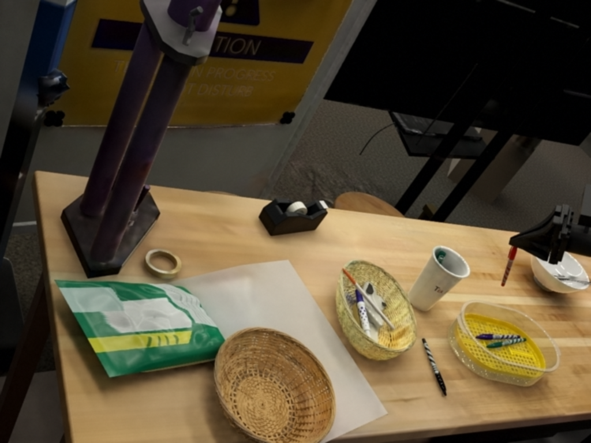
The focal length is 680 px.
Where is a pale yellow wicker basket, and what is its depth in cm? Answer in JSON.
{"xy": [347, 318], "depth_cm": 129.9}
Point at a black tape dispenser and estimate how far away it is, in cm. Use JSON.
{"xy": [287, 215], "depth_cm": 144.2}
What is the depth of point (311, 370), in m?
1.161
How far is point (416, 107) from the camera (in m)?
2.794
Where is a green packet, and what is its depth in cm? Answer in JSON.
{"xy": [149, 315], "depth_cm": 108.8}
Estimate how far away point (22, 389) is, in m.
1.610
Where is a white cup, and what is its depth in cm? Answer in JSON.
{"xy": [430, 292], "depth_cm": 146.8}
